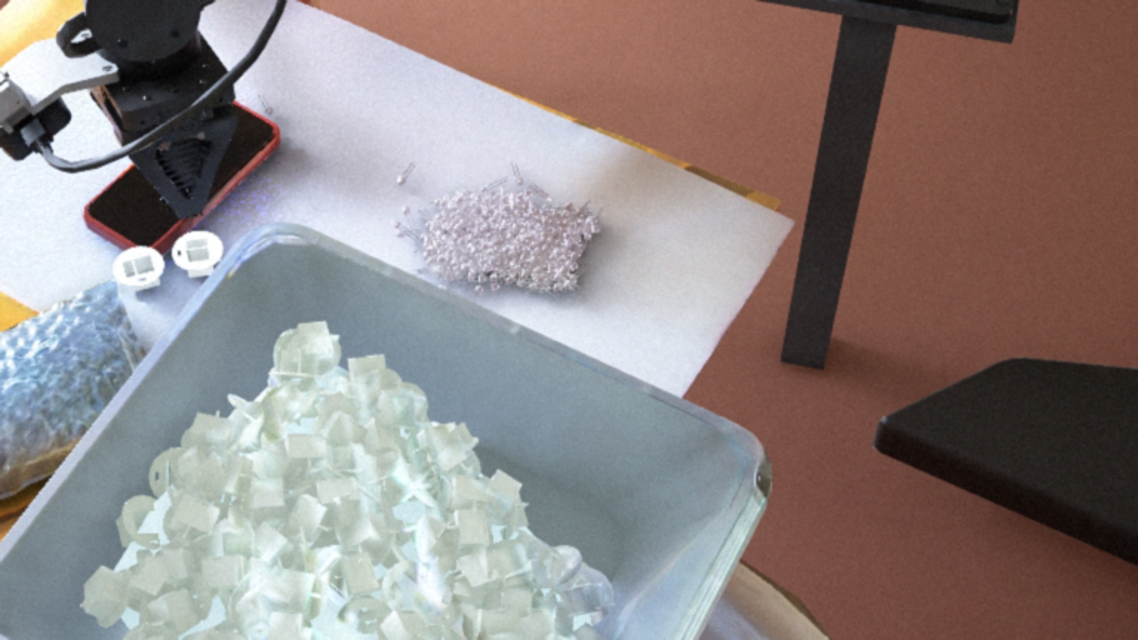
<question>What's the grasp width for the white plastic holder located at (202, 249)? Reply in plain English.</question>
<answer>A gripper closing on the white plastic holder located at (202, 249) needs an opening of about 3 cm.</answer>
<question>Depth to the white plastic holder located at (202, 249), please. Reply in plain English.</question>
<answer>Seen from the camera, the white plastic holder located at (202, 249) lies at a depth of 122 cm.</answer>
